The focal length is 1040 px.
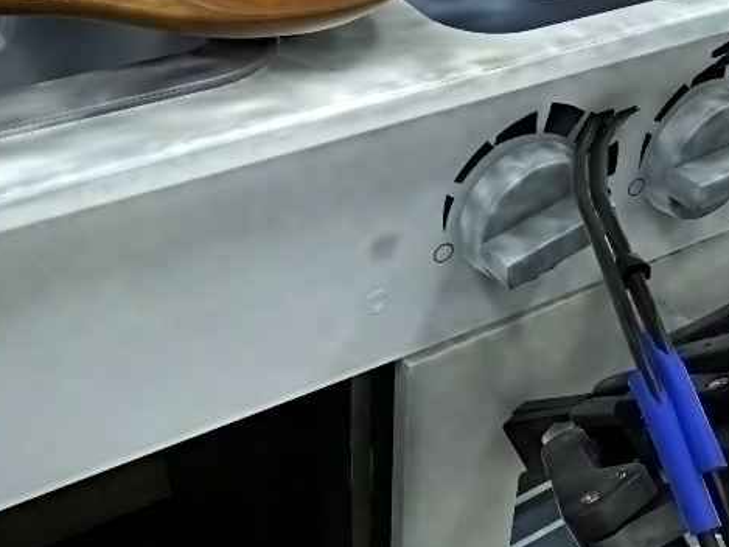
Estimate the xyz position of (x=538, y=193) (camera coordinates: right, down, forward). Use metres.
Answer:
(0.048, -0.022, 0.282)

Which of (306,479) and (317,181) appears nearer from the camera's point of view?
(317,181)

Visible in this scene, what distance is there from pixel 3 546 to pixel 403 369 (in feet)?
1.42

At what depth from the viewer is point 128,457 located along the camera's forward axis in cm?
27.8

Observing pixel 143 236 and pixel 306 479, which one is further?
pixel 306 479

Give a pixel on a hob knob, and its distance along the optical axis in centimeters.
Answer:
(715,134), 30.7 centimeters

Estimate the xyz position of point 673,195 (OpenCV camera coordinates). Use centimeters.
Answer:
(9.4, -2.4, 30.9)

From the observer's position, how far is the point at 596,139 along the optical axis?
0.970 ft

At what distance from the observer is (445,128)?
0.27 metres

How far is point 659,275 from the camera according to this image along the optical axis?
354 millimetres

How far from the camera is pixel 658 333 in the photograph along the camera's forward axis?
8.30 inches

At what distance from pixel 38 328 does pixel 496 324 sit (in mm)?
142

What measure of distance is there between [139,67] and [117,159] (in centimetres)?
3.3

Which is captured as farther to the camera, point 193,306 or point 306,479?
point 306,479

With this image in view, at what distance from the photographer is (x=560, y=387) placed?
0.36m

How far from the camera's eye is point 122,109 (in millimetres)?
226

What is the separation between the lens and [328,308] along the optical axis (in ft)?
0.93

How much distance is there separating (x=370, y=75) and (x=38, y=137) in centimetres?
7.3
